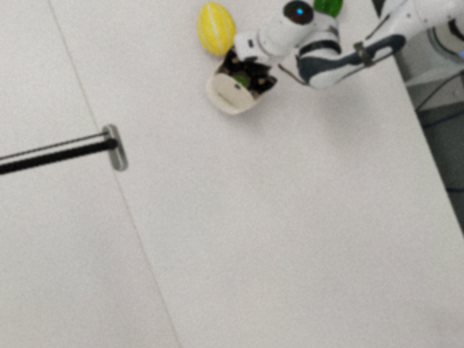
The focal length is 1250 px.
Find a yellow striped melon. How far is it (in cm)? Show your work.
Pixel: (223, 30)
Edge pixels: (216, 2), (216, 54)
Span in the image = 54 − 2 = 52 px
Real span ≈ 13.3 cm
Distance = focal length × real span / span in the image = 1250 × 13.3 / 52 = 319.7 cm
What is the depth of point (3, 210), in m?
3.059
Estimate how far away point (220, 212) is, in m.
3.173
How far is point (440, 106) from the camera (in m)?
4.125
